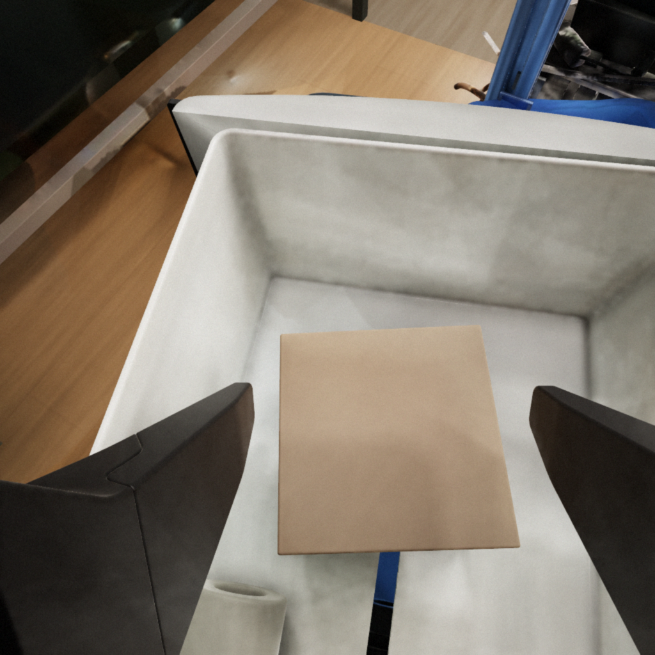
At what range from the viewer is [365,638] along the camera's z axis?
15.1 centimetres

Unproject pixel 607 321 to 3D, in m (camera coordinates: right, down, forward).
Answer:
(0.107, -0.002, 0.174)

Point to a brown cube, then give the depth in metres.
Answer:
(393, 405), 0.124 metres

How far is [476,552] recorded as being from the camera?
0.159m

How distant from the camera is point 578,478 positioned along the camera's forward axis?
0.088m

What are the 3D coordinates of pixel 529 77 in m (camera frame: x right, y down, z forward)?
(0.144, -0.178, 0.326)

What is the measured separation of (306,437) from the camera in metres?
0.122

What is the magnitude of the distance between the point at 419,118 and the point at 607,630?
0.542 feet

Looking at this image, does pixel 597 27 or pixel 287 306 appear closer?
pixel 287 306

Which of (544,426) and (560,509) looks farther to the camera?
(560,509)

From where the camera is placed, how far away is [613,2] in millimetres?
362

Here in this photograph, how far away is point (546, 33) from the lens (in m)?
0.297

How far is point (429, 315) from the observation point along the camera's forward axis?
0.643 ft

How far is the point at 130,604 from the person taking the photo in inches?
2.39

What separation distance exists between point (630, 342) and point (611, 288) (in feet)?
0.076

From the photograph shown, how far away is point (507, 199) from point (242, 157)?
8.2cm

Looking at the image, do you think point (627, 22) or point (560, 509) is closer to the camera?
point (560, 509)

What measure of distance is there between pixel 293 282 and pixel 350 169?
0.077 metres
